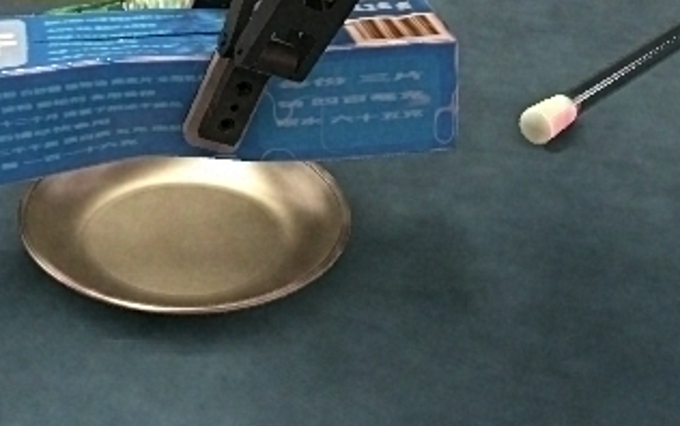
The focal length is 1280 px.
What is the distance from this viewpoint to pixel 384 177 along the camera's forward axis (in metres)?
0.59

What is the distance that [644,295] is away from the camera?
52.7 cm

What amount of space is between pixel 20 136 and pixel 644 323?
0.825 ft

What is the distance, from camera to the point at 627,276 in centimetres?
53.7

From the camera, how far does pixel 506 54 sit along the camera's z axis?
0.70 meters

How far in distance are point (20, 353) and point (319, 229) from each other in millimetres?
137

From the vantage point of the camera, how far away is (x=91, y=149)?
476 mm

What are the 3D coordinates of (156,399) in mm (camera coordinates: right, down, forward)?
(-65, 66, 453)

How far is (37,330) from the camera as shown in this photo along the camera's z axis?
1.570 ft

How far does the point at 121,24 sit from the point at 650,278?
23.9cm

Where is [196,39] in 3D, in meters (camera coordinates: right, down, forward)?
(-0.054, -0.065, 0.477)

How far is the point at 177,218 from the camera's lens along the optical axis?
1.784 ft

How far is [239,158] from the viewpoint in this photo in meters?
0.49

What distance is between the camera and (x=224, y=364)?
47.1cm

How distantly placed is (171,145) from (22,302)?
84mm

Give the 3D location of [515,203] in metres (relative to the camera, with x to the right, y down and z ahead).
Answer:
(0.078, -0.004, 0.577)
